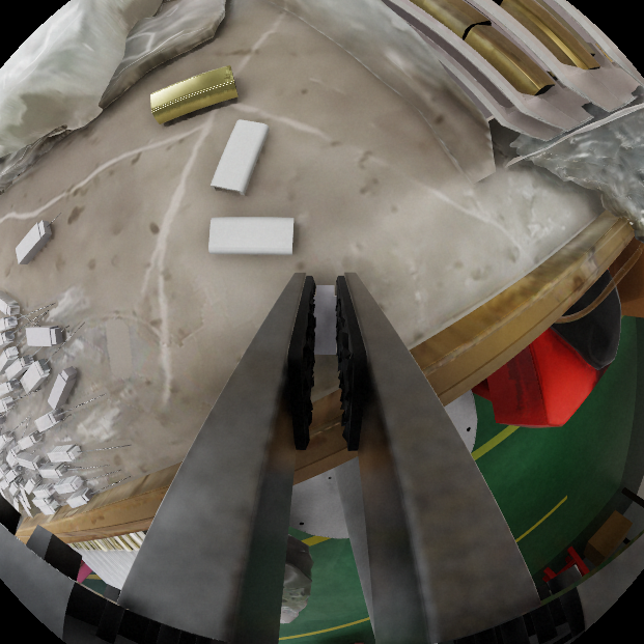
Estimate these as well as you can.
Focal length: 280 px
**Question:** Which object has the greater depth, the point at (x=558, y=227) or the white rectangular block seen at (x=226, y=235)? Format: JSON
**Answer:** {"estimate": "point at (x=558, y=227)"}

**Question:** How far is the small white block seen at (x=24, y=257) from me, looking through this camera? Answer in millimetres. Format: JSON
**Answer:** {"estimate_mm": 82}

**Question:** Depth ordering question: the point at (x=92, y=418) in front of the gold metal tube seen at (x=189, y=96) relative to the camera? Format: JSON
**Answer:** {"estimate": false}

**Question:** Find the depth of the point at (x=347, y=564). Answer in millimetres. Format: JSON
**Answer:** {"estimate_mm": 888}

**Question:** Please report the distance between the lens and the point at (x=119, y=309). Answer in millimetres. Format: JSON
**Answer:** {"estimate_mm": 100}

**Question:** what is distance of the point at (x=479, y=249) to the camera
Answer in millimetres. Format: JSON
**Answer:** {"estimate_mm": 113}

**Question:** The point at (x=341, y=77): more than 60 mm from the lens or not? Format: JSON
**Answer:** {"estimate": true}

**Question:** How far from the camera would you say the point at (x=89, y=487) is? Answer in millimetres. Format: JSON
**Answer:** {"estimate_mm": 107}

